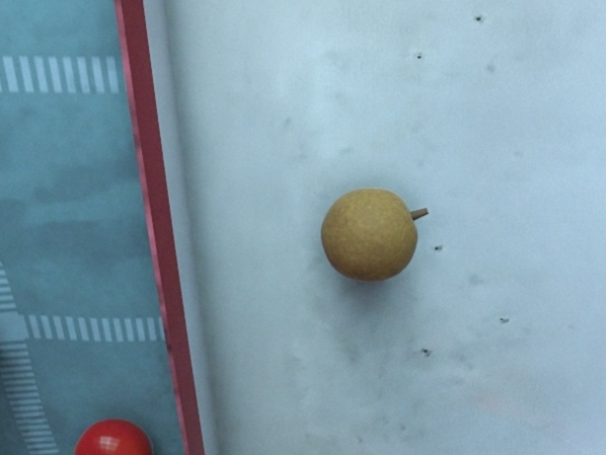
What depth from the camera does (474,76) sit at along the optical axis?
0.441 feet

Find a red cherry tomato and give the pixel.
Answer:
[127,452]

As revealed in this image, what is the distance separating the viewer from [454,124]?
140 mm

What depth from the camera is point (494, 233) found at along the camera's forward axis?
15.3 centimetres

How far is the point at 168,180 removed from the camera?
13.1 cm

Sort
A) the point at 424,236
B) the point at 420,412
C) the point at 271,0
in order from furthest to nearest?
the point at 420,412
the point at 424,236
the point at 271,0

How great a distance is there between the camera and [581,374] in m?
0.175

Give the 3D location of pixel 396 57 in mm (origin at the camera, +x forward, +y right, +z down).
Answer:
(133, 27, -50)

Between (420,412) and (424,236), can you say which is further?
(420,412)

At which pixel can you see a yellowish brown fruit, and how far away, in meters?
(363,253), 0.123 meters

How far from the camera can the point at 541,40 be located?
13.0 centimetres

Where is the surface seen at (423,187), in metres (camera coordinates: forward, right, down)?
(0.147, 0.039, -0.013)

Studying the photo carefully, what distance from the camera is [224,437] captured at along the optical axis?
0.615ft

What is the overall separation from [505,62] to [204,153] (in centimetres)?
9.5

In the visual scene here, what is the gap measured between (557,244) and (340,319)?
79 millimetres

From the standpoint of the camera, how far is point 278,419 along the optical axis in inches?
7.24

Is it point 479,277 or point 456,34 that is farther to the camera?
point 479,277

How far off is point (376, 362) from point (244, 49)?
4.72 inches

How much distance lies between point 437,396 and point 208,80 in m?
0.144
